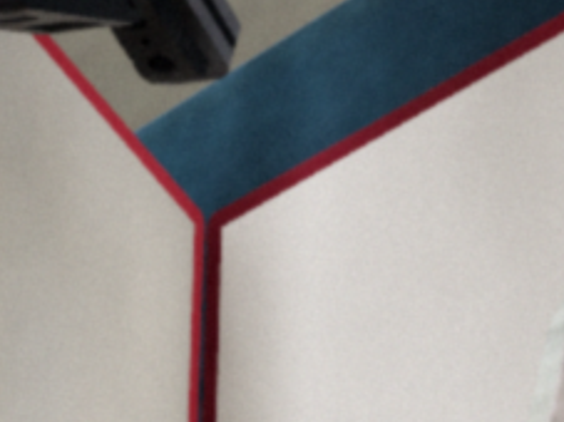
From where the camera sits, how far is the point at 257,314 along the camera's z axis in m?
1.503

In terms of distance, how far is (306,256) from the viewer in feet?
4.930

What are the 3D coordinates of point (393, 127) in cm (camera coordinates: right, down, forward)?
(2.9, -2.1, 150.8)

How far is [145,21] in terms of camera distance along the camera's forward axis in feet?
4.478

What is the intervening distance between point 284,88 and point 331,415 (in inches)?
5.14

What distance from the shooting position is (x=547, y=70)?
147.7cm

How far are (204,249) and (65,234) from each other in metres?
0.087

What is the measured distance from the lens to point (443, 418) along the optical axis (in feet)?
4.684

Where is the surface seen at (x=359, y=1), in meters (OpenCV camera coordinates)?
(0.020, -0.056, 1.557)

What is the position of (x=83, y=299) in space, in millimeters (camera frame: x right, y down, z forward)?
(-49, 22, 1457)

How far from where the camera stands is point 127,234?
1.495 m

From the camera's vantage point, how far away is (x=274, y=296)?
4.929 feet

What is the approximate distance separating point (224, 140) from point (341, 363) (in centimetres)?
11.6

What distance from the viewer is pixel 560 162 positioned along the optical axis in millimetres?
1452

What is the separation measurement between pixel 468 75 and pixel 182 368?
0.343 feet

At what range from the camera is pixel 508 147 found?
1470 millimetres

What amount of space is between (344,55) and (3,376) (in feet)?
0.608
